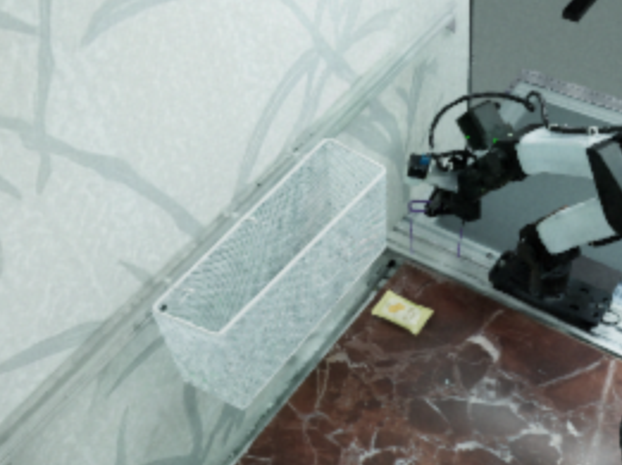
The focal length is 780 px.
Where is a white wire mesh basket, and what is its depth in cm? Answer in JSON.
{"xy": [201, 339], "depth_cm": 91.2}
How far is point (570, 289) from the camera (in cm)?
129.7
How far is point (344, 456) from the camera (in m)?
1.17
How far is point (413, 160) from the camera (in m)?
1.27
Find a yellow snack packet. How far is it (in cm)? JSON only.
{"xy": [401, 311], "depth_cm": 131.5}
